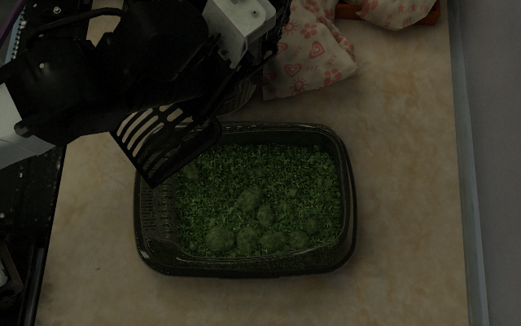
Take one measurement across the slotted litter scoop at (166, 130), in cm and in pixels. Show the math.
Physical size ≈ 7.4 cm
Edge pixels: (152, 110), (189, 162)
Apparent size = √((189 - 152)² + (162 - 110)²) = 64 px
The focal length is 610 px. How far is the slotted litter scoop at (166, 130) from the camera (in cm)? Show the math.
Depth = focal length × physical size / apparent size = 610 × 7.4 / 64 = 70.5 cm
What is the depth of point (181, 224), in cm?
102.4
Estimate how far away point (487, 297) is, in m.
1.050
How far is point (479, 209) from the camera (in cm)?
110.0
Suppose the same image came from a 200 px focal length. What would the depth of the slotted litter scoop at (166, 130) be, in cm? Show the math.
Depth = focal length × physical size / apparent size = 200 × 7.4 / 64 = 23.1 cm
